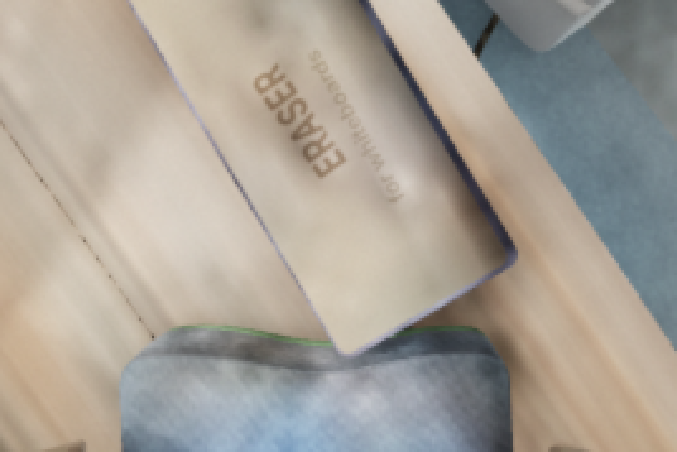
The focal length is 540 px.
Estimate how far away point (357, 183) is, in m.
0.143
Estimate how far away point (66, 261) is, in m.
0.186
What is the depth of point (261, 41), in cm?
14.2
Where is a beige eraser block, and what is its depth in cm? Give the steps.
Location: (231, 11)
Edges: (222, 159), (400, 55)
Apparent size = sqrt((400 - 222)^2 + (159 - 55)^2) = 206 px
Real size ≈ 5.5 cm
Distance from the camera = focal length * real size / apparent size = 540 * 5.5 / 206 = 14.4 cm
